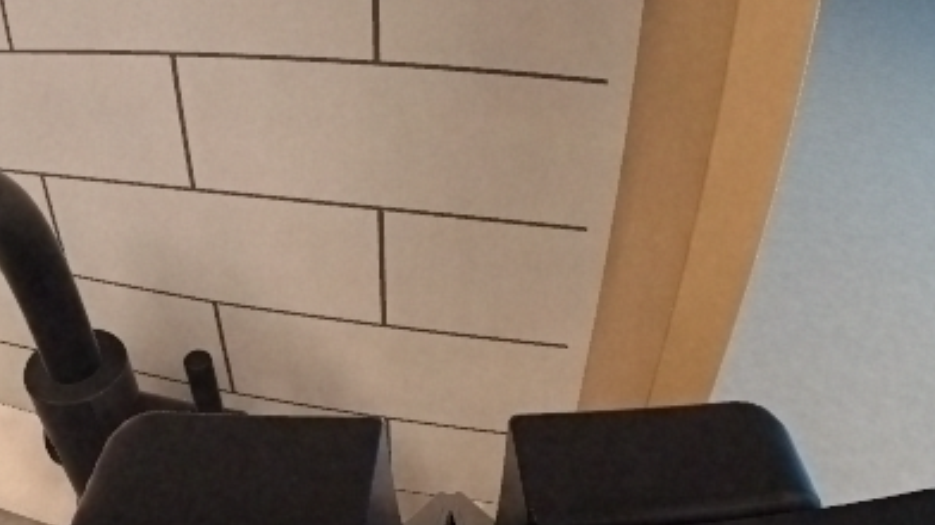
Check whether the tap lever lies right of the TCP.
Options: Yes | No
No
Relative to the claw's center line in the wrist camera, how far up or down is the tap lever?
0.2 inches up
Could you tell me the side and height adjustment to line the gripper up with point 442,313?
0.1 inches to the left, 0.5 inches up
